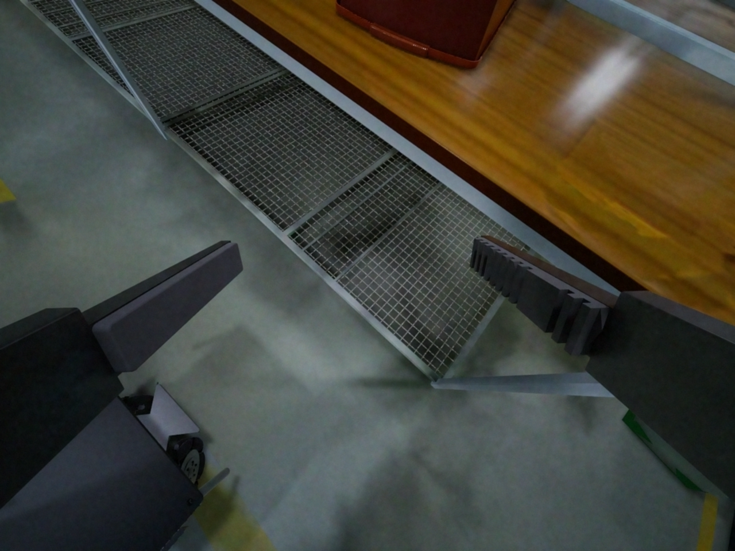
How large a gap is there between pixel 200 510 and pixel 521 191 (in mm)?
1152

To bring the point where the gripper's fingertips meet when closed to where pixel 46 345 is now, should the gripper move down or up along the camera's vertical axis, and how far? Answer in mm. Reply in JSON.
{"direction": "down", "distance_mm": 20}

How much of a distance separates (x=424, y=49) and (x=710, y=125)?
1.405 feet

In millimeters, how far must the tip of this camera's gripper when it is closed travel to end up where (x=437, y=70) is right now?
361

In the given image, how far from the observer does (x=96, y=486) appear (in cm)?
50.1

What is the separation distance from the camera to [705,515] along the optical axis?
2.965 feet

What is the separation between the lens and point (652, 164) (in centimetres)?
30.2

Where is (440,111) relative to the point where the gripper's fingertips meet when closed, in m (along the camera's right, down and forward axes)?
(0.091, -0.186, 0.194)

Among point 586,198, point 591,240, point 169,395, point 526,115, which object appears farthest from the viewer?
point 169,395

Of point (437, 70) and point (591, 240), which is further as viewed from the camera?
point (437, 70)

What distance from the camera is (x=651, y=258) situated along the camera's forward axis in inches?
9.50

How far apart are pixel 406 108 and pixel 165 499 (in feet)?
2.73

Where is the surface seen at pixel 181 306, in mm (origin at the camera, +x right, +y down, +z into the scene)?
(-48, 8, 63)

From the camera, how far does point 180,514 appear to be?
0.50m

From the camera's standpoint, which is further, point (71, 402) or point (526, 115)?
point (526, 115)

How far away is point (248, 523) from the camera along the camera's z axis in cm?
74.8

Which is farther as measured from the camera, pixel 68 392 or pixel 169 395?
pixel 169 395

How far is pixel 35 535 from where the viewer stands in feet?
1.52

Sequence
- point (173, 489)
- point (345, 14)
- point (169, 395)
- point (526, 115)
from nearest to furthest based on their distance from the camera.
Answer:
point (526, 115) < point (345, 14) < point (173, 489) < point (169, 395)

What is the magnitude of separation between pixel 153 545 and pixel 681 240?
3.142 feet

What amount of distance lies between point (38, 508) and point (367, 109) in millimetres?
935

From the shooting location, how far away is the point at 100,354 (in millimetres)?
46

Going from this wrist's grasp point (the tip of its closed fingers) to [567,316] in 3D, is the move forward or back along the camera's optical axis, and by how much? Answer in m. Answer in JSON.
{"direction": "back", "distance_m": 0.044}

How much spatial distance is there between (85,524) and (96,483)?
2.51 inches

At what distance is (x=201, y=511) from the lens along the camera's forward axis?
29.38 inches

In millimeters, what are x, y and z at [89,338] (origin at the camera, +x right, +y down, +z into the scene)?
(-50, 11, 44)

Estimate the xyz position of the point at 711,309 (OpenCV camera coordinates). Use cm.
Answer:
(31.6, 3.1, 22.6)
